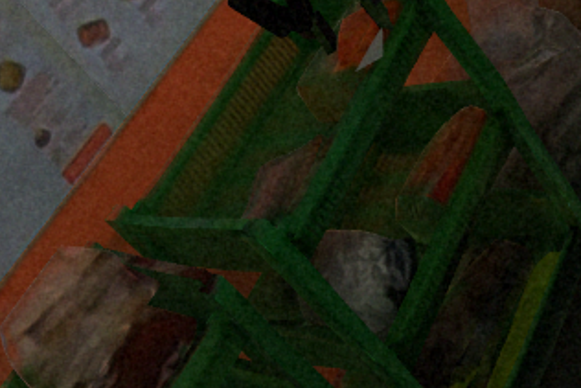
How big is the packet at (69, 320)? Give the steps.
Actual size ≈ 11.6 cm
Endpoints: (27, 383), (115, 253)
Size in pixels = sqrt((115 - 27)^2 + (383 - 253)^2) = 157 px
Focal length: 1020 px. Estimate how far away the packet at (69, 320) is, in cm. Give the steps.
Depth = focal length * actual size / size in pixels = 1020 * 11.6 / 157 = 75.4 cm
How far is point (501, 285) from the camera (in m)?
1.01
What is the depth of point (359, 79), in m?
0.81
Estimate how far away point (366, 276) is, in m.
0.84
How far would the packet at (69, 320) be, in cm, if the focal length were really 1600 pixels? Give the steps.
Depth = focal length * actual size / size in pixels = 1600 * 11.6 / 157 = 118.2 cm
